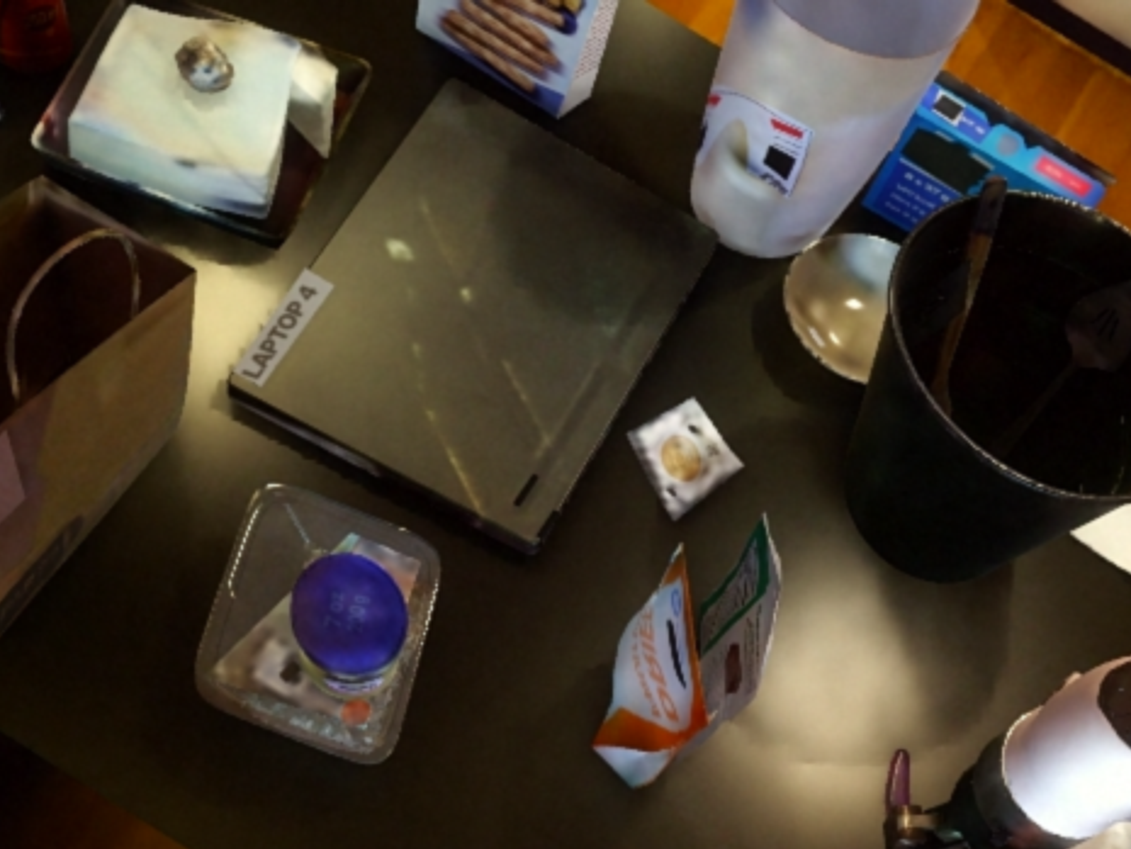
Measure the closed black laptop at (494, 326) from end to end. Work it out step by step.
True size: about 29.3 cm
Opposite edges: (335, 233), (624, 403)
Size in the image = sqrt((624 - 335)^2 + (403 - 233)^2) = 335 px
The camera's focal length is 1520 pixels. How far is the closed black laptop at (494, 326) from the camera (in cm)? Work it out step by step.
Distance = focal length * true size / size in the image = 1520 * 29.3 / 335 = 132.9 cm
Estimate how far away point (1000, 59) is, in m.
2.821
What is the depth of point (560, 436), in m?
1.294
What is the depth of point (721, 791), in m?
1.210
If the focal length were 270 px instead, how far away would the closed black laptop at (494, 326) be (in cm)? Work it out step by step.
Distance = focal length * true size / size in the image = 270 * 29.3 / 335 = 23.6 cm
